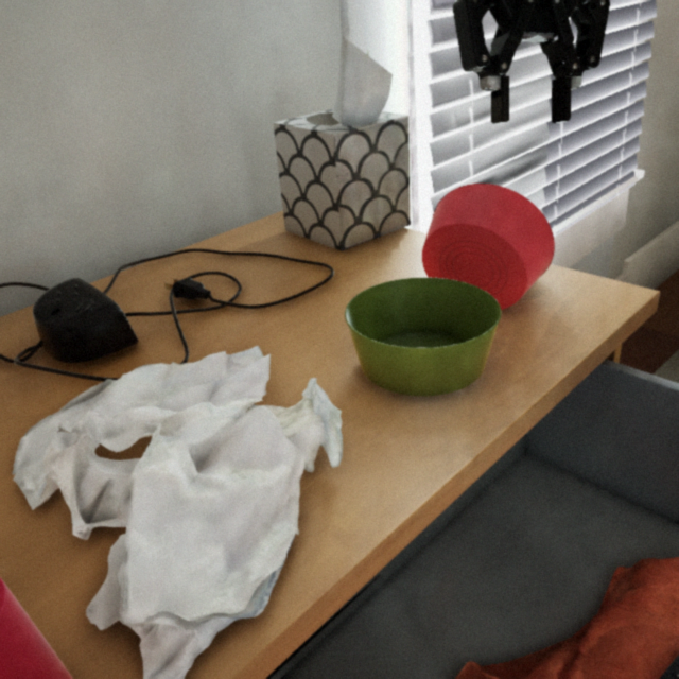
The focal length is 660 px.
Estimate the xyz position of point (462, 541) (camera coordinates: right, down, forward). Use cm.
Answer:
(12.2, 20.2, 66.1)

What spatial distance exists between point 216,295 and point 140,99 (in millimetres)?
258

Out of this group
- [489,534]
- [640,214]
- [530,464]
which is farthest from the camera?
[640,214]

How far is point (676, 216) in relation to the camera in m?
2.214

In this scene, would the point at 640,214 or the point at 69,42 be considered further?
the point at 640,214

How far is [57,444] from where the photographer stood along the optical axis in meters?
0.381

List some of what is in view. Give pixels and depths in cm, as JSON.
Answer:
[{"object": "black cable", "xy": [191, 291], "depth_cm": 65.0}, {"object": "white crumpled sheets", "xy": [213, 495], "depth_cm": 36.8}, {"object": "black alarm clock", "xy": [92, 319], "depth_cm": 55.6}, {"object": "patterned tissue box", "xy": [317, 156], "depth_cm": 72.0}, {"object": "green bowl", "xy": [410, 354], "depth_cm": 46.6}]

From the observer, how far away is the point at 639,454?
2.180 feet

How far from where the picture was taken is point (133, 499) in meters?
0.353

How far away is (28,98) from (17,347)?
0.257 metres

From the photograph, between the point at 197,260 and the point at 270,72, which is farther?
the point at 270,72

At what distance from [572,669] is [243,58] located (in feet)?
2.444

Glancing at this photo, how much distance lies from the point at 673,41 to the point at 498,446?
5.686ft

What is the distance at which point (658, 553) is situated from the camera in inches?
24.98

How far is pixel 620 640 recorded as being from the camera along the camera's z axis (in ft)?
1.772

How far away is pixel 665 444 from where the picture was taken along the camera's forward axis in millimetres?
639

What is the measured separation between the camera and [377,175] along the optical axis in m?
0.747

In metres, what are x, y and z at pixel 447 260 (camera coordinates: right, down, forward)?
(0.097, -0.071, 0.595)
